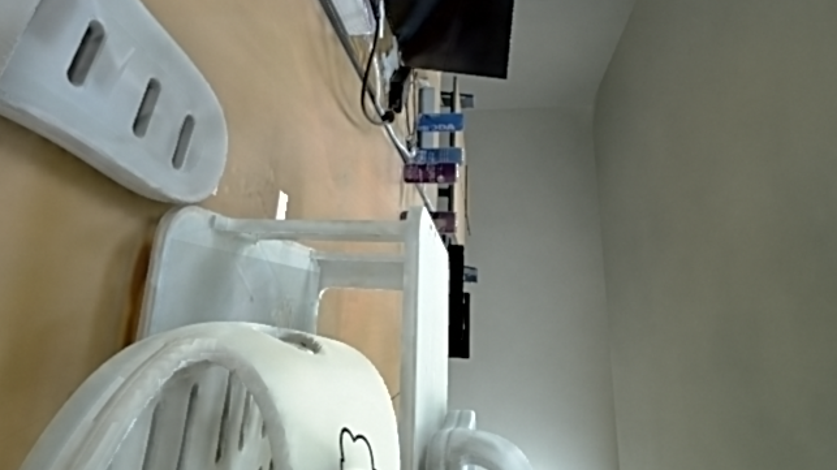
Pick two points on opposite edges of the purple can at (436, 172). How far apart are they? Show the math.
Physical span ≈ 13.3 cm
Endpoints: (402, 172), (457, 172)
Span in pixels = 457 - 402 = 55 px
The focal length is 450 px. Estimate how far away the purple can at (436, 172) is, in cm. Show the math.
Distance = focal length × physical span / span in pixels = 450 × 13.3 / 55 = 108.8 cm
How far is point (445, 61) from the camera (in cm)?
99.5
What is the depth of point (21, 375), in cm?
19.6
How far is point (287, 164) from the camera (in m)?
0.458
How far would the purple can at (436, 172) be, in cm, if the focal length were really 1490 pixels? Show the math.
Distance = focal length × physical span / span in pixels = 1490 × 13.3 / 55 = 360.3 cm
